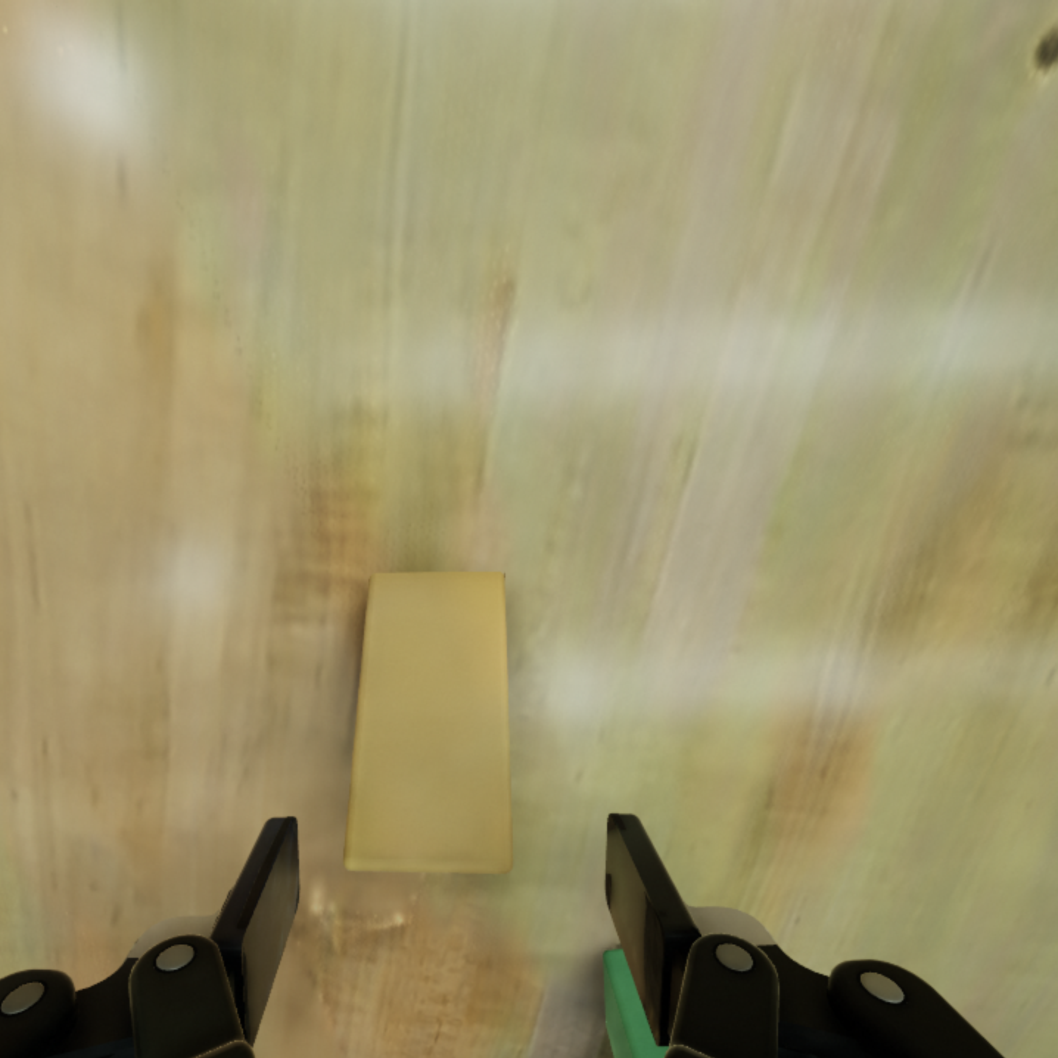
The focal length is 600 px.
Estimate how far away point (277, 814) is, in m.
0.19
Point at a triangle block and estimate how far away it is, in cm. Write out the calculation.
Pixel: (422, 747)
Edge pixels: (428, 571), (428, 871)
Size in the image = 871 − 571 = 300 px
True size ≈ 7.2 cm
Depth = focal length × true size ÷ size in the image = 600 × 7.2 ÷ 300 = 14.4 cm
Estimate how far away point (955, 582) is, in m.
0.17
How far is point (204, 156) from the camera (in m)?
0.13
